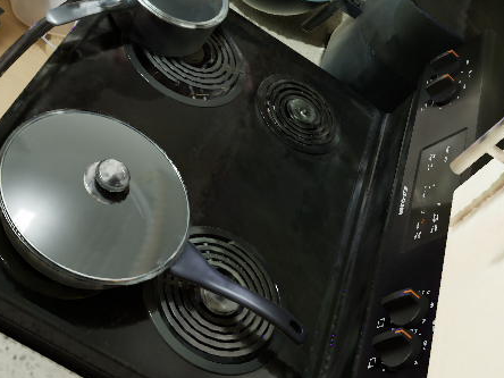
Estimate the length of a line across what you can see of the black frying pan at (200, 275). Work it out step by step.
Real size: about 19.2 cm
Edges: (178, 258), (304, 325)
Size in pixels = sqrt((304 - 178)^2 + (325 - 258)^2) = 143 px
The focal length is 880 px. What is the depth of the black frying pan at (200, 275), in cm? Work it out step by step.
Depth = focal length * real size / size in pixels = 880 * 19.2 / 143 = 118.2 cm
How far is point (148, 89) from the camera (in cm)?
141.6
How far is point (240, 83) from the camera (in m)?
1.542
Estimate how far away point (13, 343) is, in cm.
109.7
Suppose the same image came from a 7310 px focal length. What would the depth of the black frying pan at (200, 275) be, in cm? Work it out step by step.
Depth = focal length * real size / size in pixels = 7310 * 19.2 / 143 = 981.5 cm
